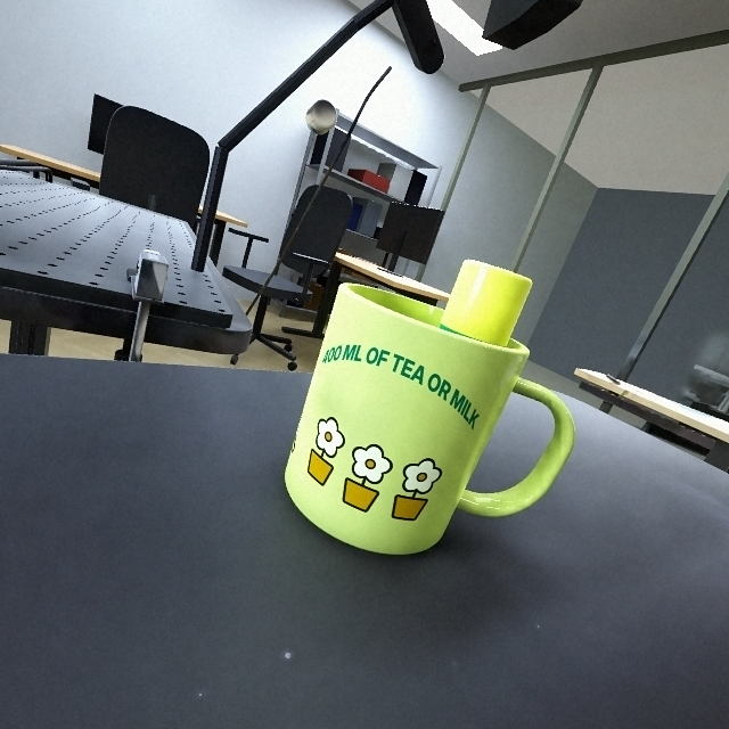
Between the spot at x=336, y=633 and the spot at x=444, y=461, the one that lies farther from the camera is the spot at x=444, y=461.
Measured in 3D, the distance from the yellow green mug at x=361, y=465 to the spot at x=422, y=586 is 0.053 m.
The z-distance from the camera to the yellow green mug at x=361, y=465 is 0.156 m.
